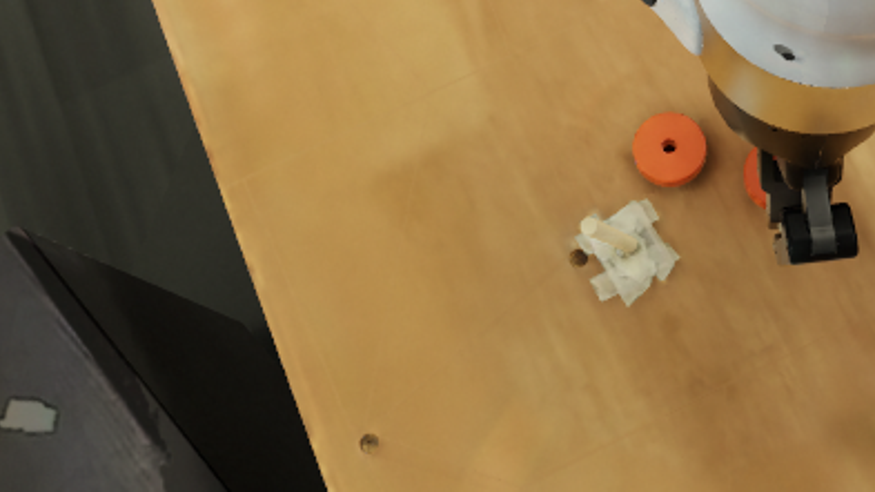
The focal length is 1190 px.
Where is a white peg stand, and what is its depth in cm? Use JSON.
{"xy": [622, 257], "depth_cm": 58.3}
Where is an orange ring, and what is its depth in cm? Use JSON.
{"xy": [664, 172], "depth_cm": 59.0}
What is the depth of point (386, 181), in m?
0.610
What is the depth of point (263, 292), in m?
0.595
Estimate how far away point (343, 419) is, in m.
0.571
